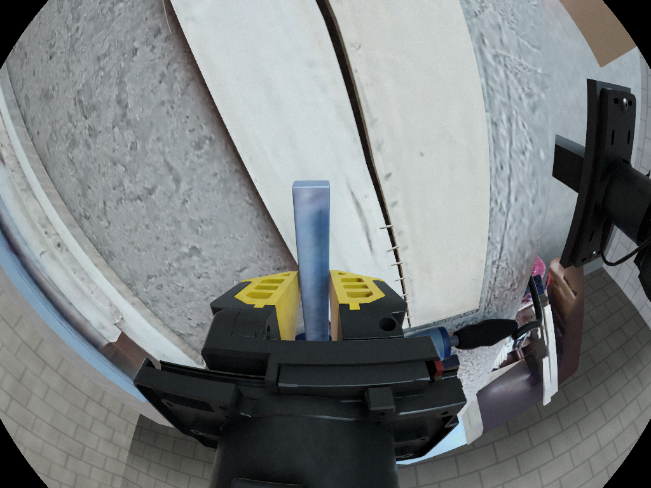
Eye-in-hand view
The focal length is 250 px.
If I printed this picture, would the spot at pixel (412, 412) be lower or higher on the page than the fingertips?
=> Lower
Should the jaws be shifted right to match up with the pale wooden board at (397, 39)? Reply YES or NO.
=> YES
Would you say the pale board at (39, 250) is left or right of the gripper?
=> Left
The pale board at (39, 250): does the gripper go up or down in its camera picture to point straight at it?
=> Up
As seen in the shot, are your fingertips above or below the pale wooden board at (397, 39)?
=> Below
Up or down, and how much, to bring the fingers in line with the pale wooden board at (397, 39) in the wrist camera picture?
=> 143 mm up
